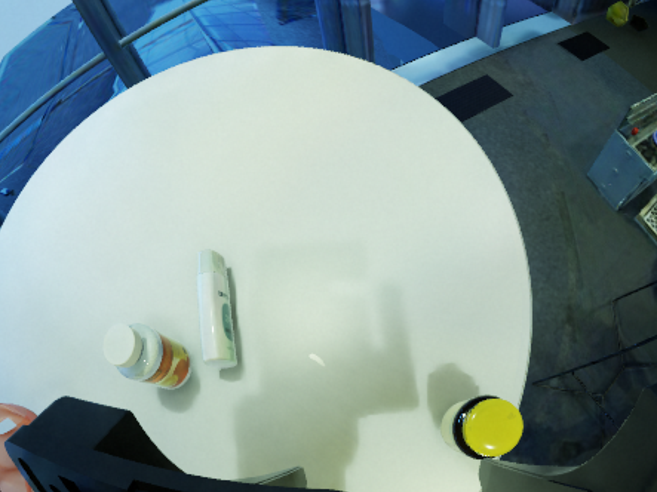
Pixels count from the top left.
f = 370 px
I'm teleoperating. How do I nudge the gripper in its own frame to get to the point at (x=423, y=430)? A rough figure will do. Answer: Right 4 cm, down 12 cm, forward 15 cm.
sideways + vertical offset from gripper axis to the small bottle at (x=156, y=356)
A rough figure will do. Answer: Left 20 cm, down 5 cm.
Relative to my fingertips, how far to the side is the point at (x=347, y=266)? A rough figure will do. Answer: Left 4 cm.
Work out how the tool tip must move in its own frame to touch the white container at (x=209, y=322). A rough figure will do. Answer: Left 17 cm, down 3 cm, forward 19 cm.
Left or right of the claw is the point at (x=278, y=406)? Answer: Left.
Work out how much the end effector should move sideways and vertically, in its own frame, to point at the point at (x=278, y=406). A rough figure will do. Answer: Left 10 cm, down 11 cm.
